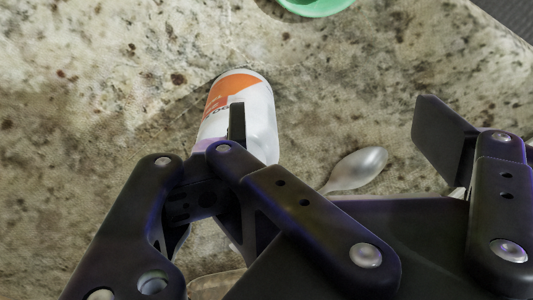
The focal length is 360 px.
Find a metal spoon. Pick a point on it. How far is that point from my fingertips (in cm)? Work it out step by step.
Where the fingertips would meet: at (324, 111), depth ≈ 16.6 cm
Metal spoon: at (352, 177), depth ≈ 30.3 cm
Forward = object depth - fingertip depth = 30.3 - 16.6 = 13.7 cm
Right of the fingertips ≈ 5.6 cm
Down from the fingertips ≈ 5.5 cm
Straight-line distance = √(forward² + right² + down²) = √(13.7² + 5.6² + 5.5²) = 15.8 cm
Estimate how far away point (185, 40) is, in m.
0.269
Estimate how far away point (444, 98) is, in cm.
28.1
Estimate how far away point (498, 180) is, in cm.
8.5
